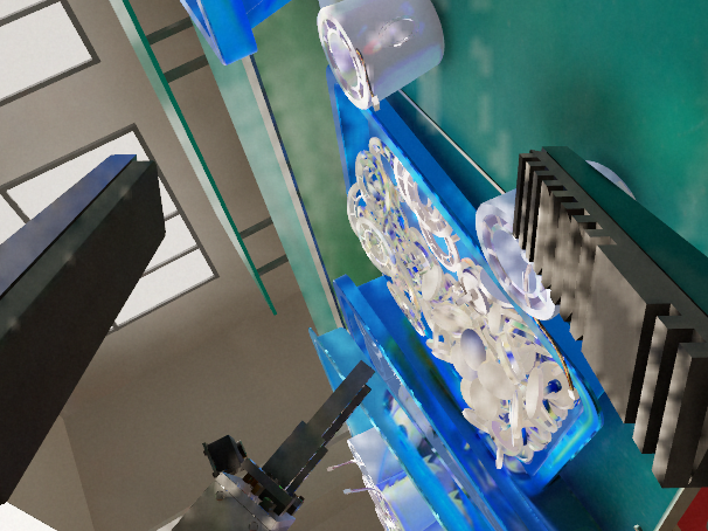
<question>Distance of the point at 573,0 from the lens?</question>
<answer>About 269 mm from the camera.</answer>
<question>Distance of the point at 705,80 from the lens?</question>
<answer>About 228 mm from the camera.</answer>
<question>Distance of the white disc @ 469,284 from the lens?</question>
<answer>About 478 mm from the camera.</answer>
